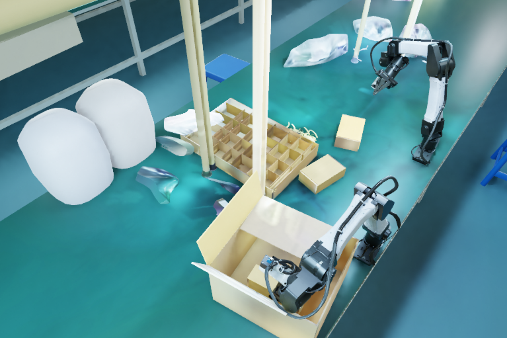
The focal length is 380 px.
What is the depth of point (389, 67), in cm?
171.1
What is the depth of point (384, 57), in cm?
177.4
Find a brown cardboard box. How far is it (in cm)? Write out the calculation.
Pixel: (312, 173)
Endpoints: (304, 184), (339, 162)
Span in the image = sqrt((339 - 304)^2 + (184 - 162)^2) = 41 px
Real span: about 17.9 cm
Depth = focal length * real span / span in the image = 380 * 17.9 / 41 = 165.9 cm
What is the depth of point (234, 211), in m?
1.127
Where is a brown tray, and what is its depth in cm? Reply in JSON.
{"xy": [283, 182], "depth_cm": 152.4}
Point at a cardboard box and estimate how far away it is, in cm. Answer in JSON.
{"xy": [347, 133], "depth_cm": 172.2}
